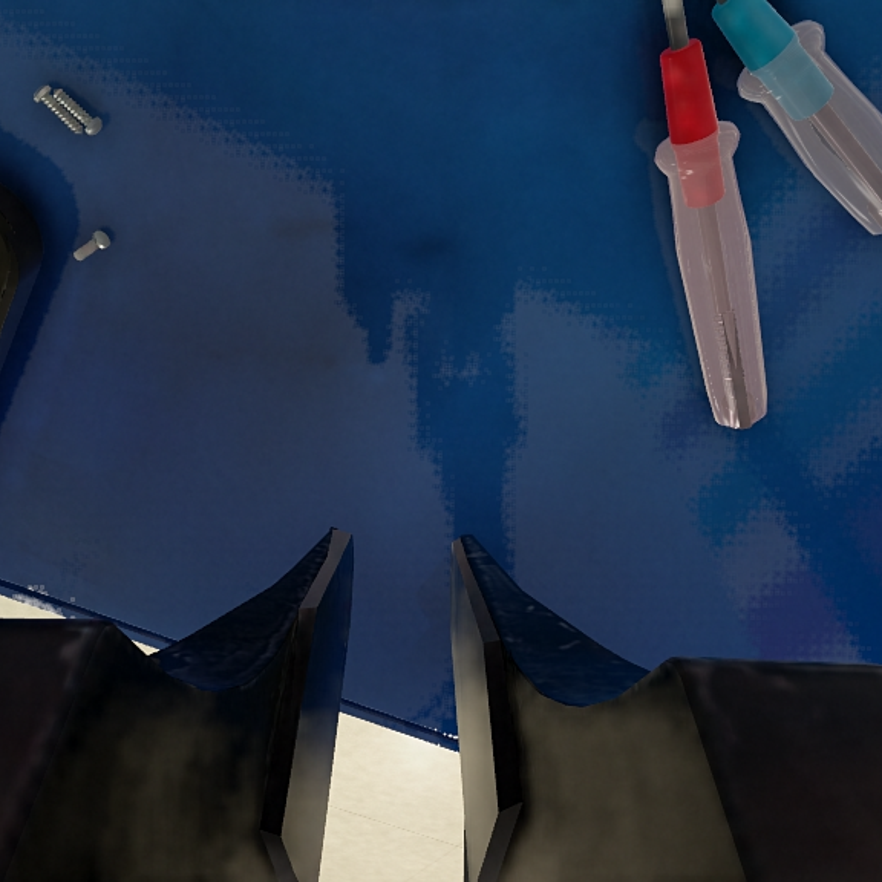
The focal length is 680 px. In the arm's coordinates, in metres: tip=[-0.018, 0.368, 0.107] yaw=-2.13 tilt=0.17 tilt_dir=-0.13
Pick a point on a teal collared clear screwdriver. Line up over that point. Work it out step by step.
Teal collared clear screwdriver: at (847, 132)
Where the gripper would land: (414, 409)
Offset right in the picture: about 0.073 m
Offset up in the picture: about 0.073 m
Picture right, in the arm's axes = (cos(yaw), sin(yaw)) = (cos(-2.13), sin(-2.13)) = (-0.531, -0.848)
Picture up, in the arm's axes = (-sin(yaw), cos(yaw)) = (0.848, -0.531)
Move = offset right * picture right + offset up * picture up = 0.073 * (-0.531, -0.848) + 0.073 * (0.848, -0.531) = (0.023, -0.101) m
Goal = tip + move = (-0.018, 0.368) + (0.023, -0.101) = (0.005, 0.267) m
Length of the move = sqrt(0.023^2 + (-0.101)^2) = 0.104 m
Lined up to begin with (within 0.02 m)? 0.104 >= 0.02, so no
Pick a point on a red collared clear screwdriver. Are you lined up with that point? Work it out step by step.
Red collared clear screwdriver: at (714, 143)
Where the gripper would land: (414, 409)
Offset right in the picture: about 0.051 m
Offset up in the picture: about 0.071 m
Picture right, in the arm's axes = (cos(yaw), sin(yaw)) = (cos(-2.13), sin(-2.13)) = (-0.531, -0.848)
Picture up, in the arm's axes = (-sin(yaw), cos(yaw)) = (0.848, -0.531)
Move = offset right * picture right + offset up * picture up = 0.051 * (-0.531, -0.848) + 0.071 * (0.848, -0.531) = (0.033, -0.081) m
Goal = tip + move = (-0.018, 0.368) + (0.033, -0.081) = (0.015, 0.287) m
Length of the move = sqrt(0.033^2 + (-0.081)^2) = 0.087 m
Lined up (within 0.02 m)? 0.087 >= 0.02, so no
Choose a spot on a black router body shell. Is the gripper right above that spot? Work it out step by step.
Black router body shell: at (26, 228)
Where the gripper would land: (414, 409)
Offset right in the picture: about -0.086 m
Offset up in the picture: about 0.047 m
Picture right, in the arm's axes = (cos(yaw), sin(yaw)) = (cos(-2.13), sin(-2.13)) = (-0.531, -0.848)
Picture up, in the arm's axes = (-sin(yaw), cos(yaw)) = (0.848, -0.531)
Move = offset right * picture right + offset up * picture up = -0.086 * (-0.531, -0.848) + 0.047 * (0.848, -0.531) = (0.086, 0.048) m
Goal = tip + move = (-0.018, 0.368) + (0.086, 0.048) = (0.068, 0.416) m
Length of the move = sqrt(0.086^2 + 0.048^2) = 0.098 m
Lined up (within 0.02 m)? 0.098 >= 0.02, so no
